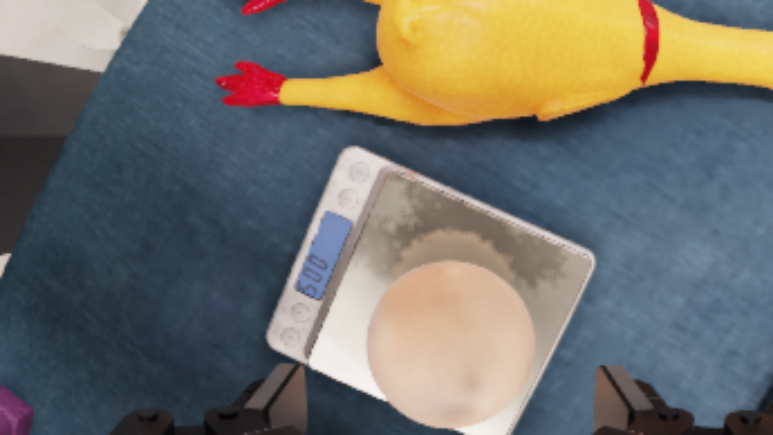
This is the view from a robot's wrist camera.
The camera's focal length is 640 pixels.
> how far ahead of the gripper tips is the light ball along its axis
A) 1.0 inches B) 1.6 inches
A
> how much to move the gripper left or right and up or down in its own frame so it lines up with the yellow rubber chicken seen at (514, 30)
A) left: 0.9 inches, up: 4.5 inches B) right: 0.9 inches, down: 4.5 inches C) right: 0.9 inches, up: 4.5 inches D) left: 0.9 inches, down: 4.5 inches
C
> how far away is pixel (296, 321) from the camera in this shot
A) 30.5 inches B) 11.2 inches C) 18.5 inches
B
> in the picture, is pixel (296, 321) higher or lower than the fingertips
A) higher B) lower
A
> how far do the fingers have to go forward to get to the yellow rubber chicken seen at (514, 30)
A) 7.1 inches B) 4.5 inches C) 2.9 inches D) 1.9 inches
D
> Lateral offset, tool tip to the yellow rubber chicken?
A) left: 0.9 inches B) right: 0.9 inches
B
